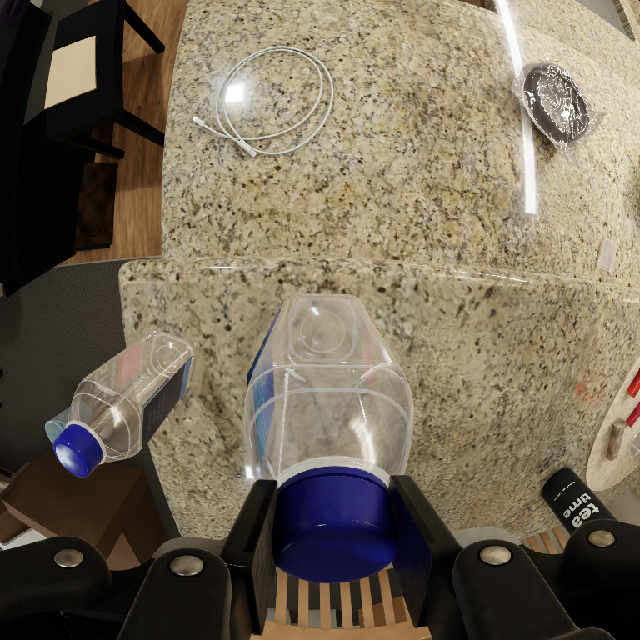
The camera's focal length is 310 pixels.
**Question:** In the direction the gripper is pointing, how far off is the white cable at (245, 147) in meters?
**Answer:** 0.251

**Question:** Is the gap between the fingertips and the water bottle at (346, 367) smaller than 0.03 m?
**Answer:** Nope.

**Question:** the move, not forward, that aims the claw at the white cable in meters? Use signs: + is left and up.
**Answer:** [+0.099, +0.293]

